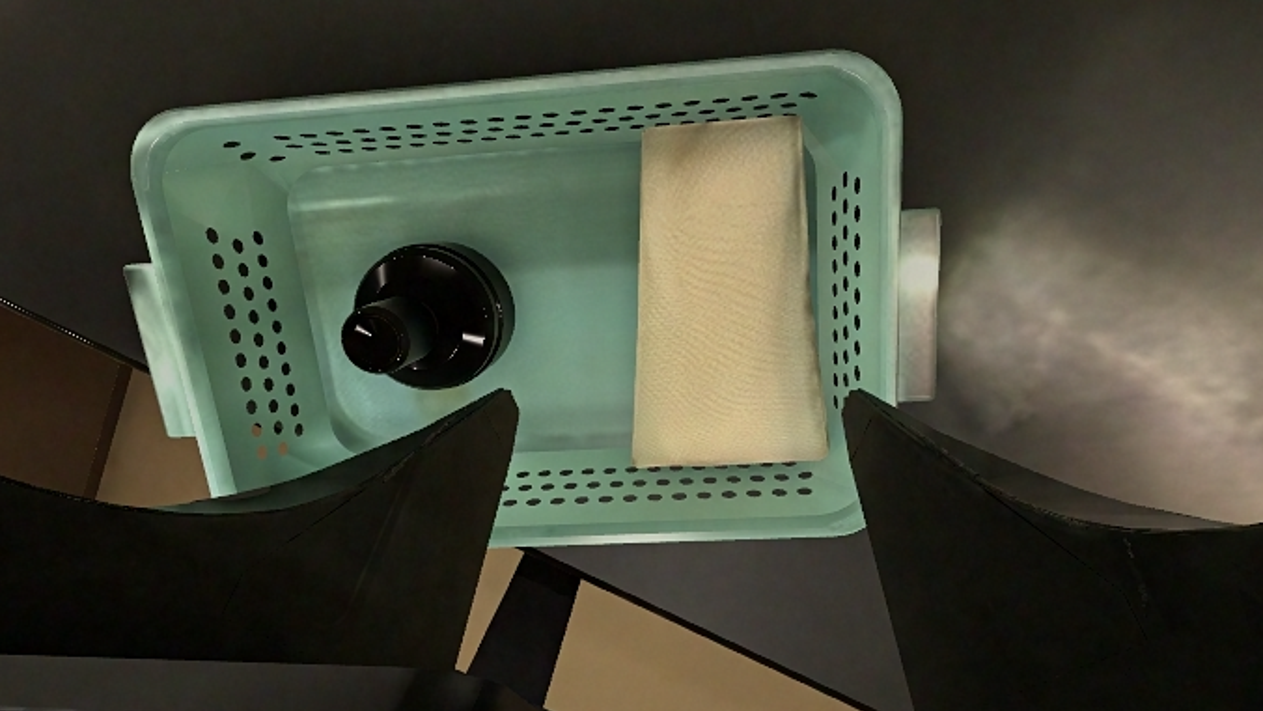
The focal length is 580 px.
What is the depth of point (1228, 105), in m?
0.242
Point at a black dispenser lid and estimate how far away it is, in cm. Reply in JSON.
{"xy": [400, 334], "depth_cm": 21.1}
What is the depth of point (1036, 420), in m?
0.276
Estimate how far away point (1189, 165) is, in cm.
24.8
